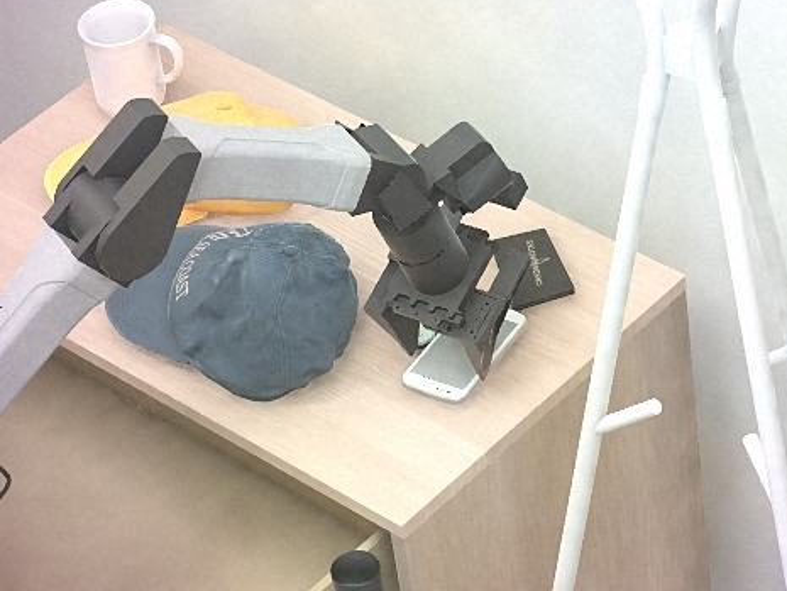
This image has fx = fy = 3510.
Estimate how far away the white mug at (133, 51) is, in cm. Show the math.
Physical span ≈ 9.4 cm
Opposite edges: (88, 64), (175, 40)
Span in pixels = √((175 − 88)² + (64 − 40)²) = 90 px
Distance = focal length × physical span ÷ span in pixels = 3510 × 9.4 ÷ 90 = 366.6 cm
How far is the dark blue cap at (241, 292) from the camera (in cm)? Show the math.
Physical span ≈ 16.0 cm
Opposite edges: (201, 372), (277, 221)
Span in pixels = √((277 − 201)² + (372 − 221)²) = 169 px
Distance = focal length × physical span ÷ span in pixels = 3510 × 16.0 ÷ 169 = 332.3 cm
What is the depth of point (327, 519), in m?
3.349
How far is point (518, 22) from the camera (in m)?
3.366
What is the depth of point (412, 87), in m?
3.552
